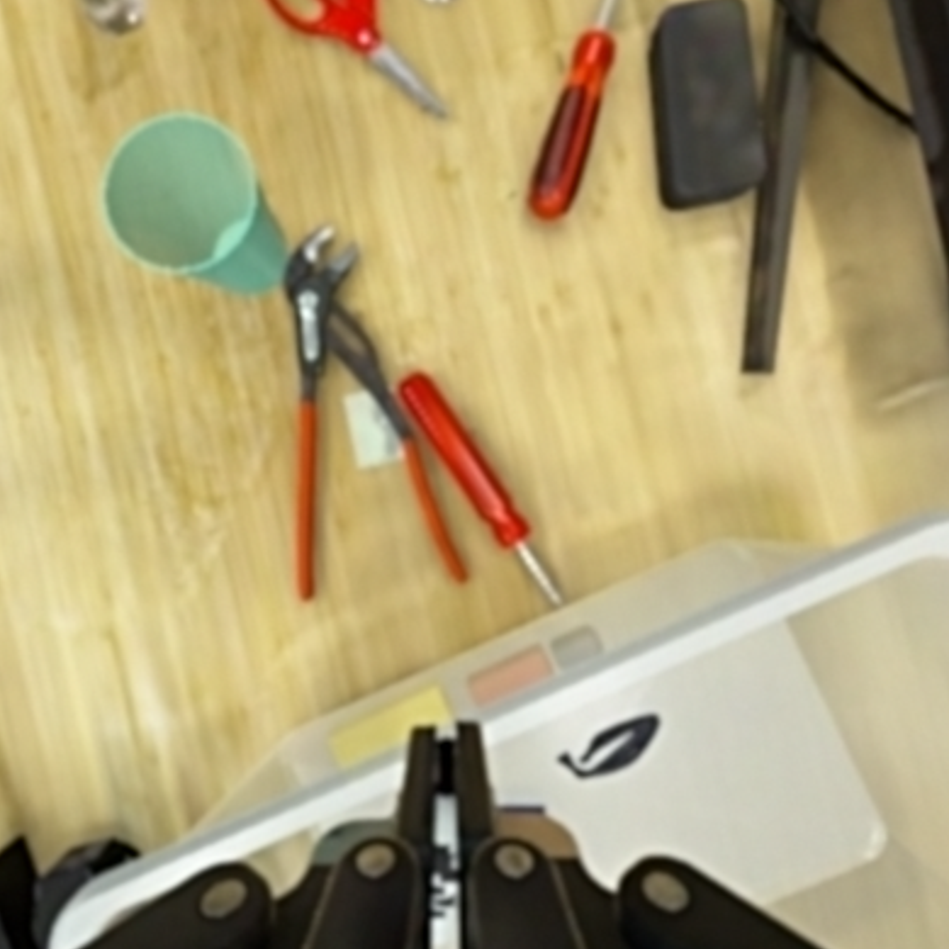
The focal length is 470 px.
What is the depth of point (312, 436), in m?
0.304
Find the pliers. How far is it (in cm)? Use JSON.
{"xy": [315, 310], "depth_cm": 30.2}
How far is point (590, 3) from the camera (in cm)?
30.8
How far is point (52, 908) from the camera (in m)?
0.297
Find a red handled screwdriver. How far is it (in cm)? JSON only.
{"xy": [553, 173], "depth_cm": 27.6}
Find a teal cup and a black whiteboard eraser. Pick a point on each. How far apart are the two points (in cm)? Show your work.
Teal cup: at (181, 188), depth ≈ 27.3 cm
Black whiteboard eraser: at (697, 159), depth ≈ 28.1 cm
Offset in the image plane ≈ 30.3 cm
Depth offset = 28.1 - 27.3 = 0.8 cm
Total distance = √(offset in the image plane² + depth offset²) = √(30.3² + 0.8²) = 30.3 cm
